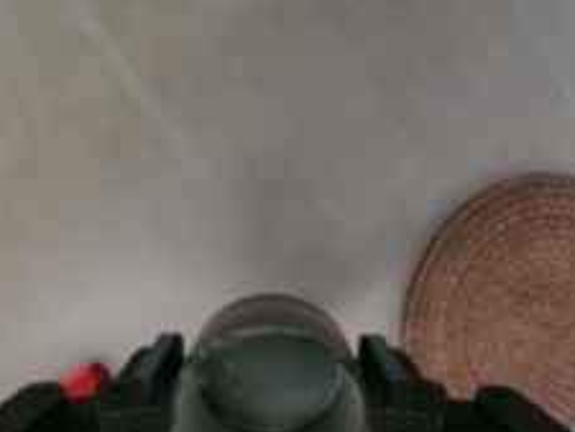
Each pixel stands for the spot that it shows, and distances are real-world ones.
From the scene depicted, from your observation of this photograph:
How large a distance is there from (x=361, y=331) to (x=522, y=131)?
131mm

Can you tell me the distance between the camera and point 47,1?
0.680ft

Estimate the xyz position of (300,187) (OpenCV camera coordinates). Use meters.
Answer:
(0.006, -0.013, 0.221)

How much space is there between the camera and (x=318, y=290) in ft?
0.742

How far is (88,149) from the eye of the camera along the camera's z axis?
21.5 cm

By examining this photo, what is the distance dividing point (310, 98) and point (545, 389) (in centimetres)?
20.2

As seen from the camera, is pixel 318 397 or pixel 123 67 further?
pixel 123 67

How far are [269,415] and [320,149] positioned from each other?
0.120 m

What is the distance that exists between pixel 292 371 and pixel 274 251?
75 millimetres

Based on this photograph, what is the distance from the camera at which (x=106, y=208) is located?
0.717 ft

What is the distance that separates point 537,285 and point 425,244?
6.7 cm

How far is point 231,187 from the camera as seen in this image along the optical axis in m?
0.220

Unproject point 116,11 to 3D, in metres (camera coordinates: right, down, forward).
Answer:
(-0.083, -0.101, 0.210)

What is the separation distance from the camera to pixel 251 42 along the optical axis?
0.214 meters

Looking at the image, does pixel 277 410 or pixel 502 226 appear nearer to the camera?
pixel 277 410

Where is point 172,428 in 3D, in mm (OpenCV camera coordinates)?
(-32, 59, 121)

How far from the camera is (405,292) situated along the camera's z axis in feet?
0.748

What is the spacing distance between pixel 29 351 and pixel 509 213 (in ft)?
0.852

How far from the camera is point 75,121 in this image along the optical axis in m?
0.214

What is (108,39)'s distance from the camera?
211mm
